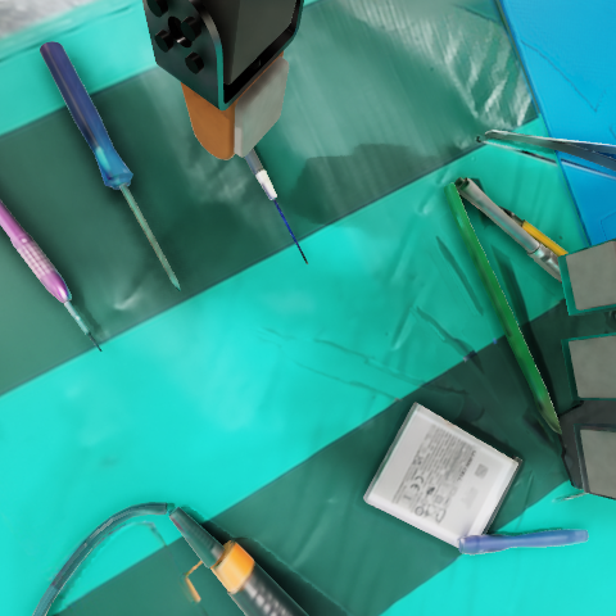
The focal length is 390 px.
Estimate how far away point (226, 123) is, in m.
0.112
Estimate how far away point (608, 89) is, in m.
0.204
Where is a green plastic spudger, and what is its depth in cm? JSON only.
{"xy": [457, 213], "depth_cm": 18.9}
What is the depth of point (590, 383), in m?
0.174
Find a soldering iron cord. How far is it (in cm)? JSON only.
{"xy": [80, 551], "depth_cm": 16.2}
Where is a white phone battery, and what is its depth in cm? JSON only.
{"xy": [471, 490], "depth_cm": 19.7}
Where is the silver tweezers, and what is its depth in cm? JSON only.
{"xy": [580, 150], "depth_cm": 19.5}
